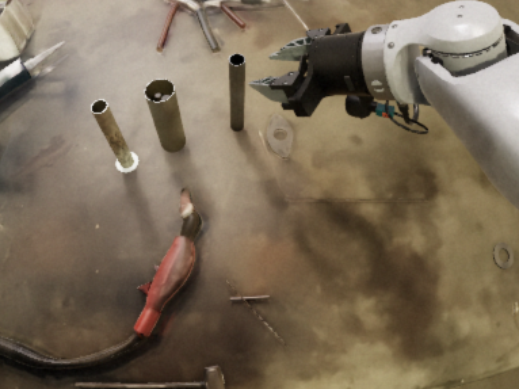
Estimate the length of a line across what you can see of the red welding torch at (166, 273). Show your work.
True size ≈ 18.5 cm
Edge pixels: (139, 333), (196, 208)
Size in pixels = sqrt((196 - 139)^2 + (333 - 208)^2) = 137 px
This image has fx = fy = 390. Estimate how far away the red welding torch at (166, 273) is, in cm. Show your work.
Distance from the camera = focal length * true size / size in pixels = 390 * 18.5 / 137 = 52.7 cm
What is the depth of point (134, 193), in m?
0.58
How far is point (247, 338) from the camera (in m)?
0.49
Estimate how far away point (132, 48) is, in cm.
70.8
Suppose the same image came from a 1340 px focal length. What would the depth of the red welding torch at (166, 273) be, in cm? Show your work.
Distance from the camera = focal length * true size / size in pixels = 1340 * 18.5 / 137 = 180.9 cm
